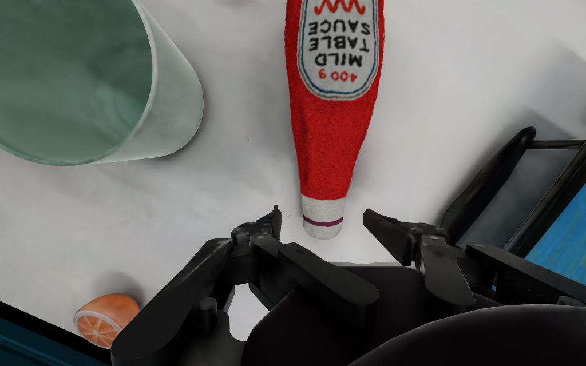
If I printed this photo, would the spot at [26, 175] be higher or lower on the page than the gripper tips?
higher

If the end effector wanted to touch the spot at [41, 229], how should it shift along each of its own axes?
left 301 millimetres; down 24 millimetres; forward 26 millimetres

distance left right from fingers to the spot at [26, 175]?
left 306 millimetres

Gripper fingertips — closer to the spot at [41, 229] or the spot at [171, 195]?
the spot at [171, 195]

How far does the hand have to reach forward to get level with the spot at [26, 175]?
25 millimetres

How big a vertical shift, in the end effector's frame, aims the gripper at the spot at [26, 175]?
up 35 millimetres

